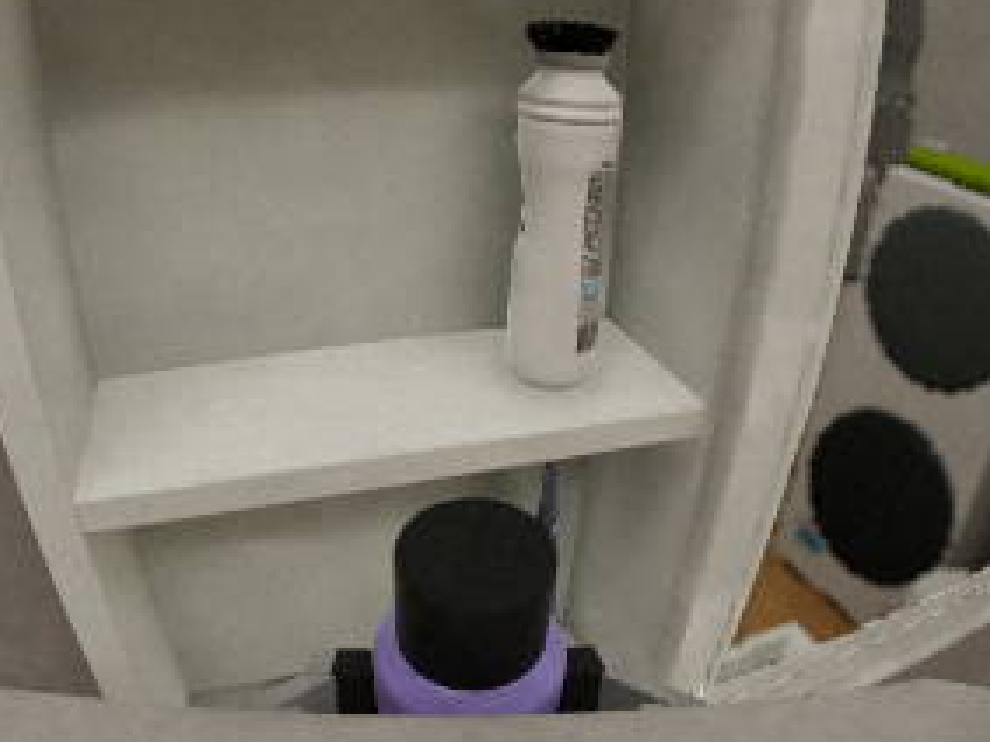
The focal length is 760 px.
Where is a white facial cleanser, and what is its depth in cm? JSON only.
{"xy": [578, 127], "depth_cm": 24.9}
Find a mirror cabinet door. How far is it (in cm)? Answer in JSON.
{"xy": [862, 519], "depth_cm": 37.3}
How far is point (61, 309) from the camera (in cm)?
26.3
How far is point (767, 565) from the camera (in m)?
0.362
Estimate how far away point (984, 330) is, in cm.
32.9
